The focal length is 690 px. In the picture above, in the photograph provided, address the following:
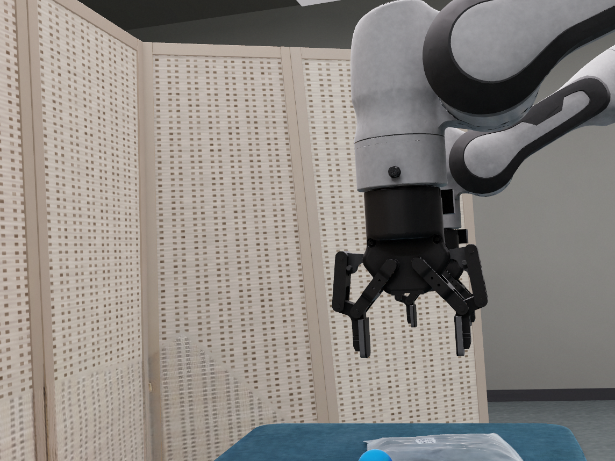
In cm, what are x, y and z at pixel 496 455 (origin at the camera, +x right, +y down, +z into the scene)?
(35.1, 41.8, 127.4)

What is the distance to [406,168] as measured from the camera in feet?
2.049

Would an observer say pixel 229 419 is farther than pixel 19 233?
Yes

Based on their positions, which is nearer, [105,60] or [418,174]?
[418,174]

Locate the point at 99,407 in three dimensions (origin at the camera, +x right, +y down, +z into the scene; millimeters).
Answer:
(-473, 403, 1580)

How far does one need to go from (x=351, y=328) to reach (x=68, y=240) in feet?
2.899

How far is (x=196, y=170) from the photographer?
192.4 centimetres

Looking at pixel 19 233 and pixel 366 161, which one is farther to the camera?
pixel 19 233

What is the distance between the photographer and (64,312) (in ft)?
4.781

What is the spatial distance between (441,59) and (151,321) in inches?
57.69

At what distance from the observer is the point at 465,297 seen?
1.125 metres

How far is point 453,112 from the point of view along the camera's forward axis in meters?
0.620

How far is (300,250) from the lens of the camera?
1.999m

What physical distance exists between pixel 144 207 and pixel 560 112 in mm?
1185

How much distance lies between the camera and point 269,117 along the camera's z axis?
199.4cm

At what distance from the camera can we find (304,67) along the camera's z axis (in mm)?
2033

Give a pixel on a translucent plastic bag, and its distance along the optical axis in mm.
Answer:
(420, 448), 1321 mm

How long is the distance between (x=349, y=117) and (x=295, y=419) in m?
0.897
